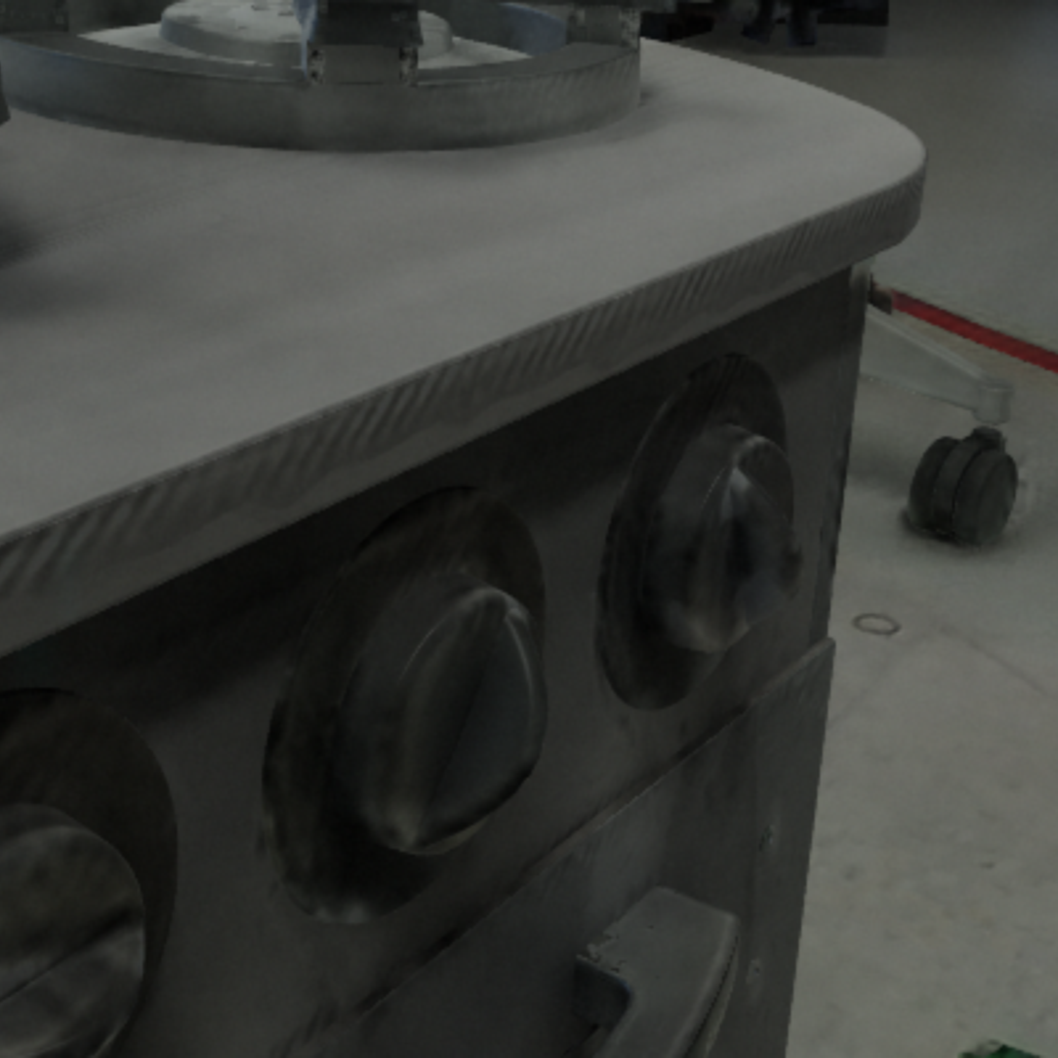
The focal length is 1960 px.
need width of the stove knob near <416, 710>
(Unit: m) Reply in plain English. Looks like 0.026 m.
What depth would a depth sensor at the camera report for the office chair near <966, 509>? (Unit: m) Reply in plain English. Estimated at 1.305 m.
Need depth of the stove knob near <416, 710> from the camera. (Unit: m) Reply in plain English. That's 0.245 m.
